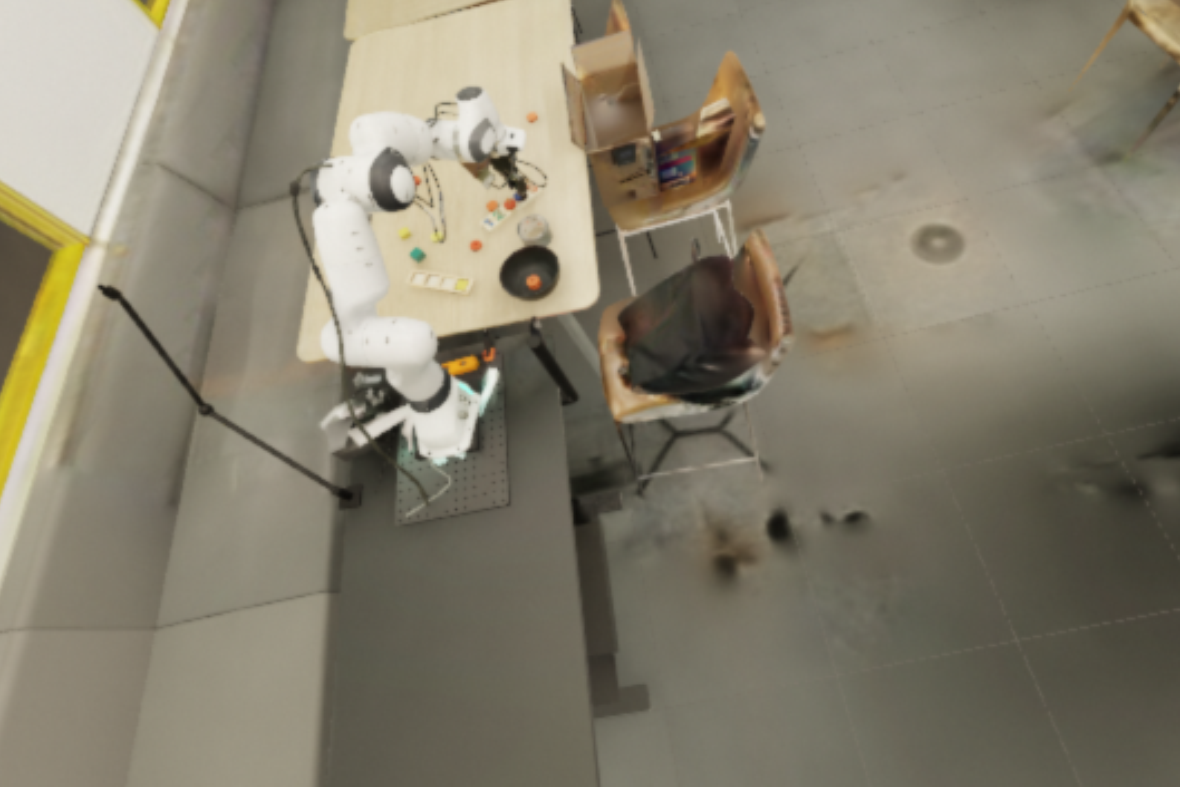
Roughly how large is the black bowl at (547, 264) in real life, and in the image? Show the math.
Physical span: about 16.4 cm
Edge pixels: (500, 273), (559, 273)
Span in the image = 559 - 500 = 59 px
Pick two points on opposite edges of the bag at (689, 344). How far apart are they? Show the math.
Physical span: about 34.7 cm
Edge pixels: (670, 274), (703, 390)
Span in the image = sqrt((703 - 670)^2 + (390 - 274)^2) = 121 px
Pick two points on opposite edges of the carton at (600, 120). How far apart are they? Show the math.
Physical span: about 26.7 cm
Edge pixels: (569, 126), (653, 112)
Span in the image = sqrt((653 - 569)^2 + (126 - 112)^2) = 85 px
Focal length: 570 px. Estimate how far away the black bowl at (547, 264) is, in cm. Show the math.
Distance from the camera = focal length * physical span / span in the image = 570 * 16.4 / 59 = 158.4 cm
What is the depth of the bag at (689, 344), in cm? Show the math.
Distance from the camera = focal length * physical span / span in the image = 570 * 34.7 / 121 = 163.5 cm
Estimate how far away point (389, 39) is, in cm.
227.9
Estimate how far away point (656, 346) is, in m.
1.639
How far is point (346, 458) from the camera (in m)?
1.578
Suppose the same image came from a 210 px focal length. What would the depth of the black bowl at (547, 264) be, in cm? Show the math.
Distance from the camera = focal length * physical span / span in the image = 210 * 16.4 / 59 = 58.4 cm
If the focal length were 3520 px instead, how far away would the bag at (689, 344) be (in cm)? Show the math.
Distance from the camera = focal length * physical span / span in the image = 3520 * 34.7 / 121 = 1009.5 cm
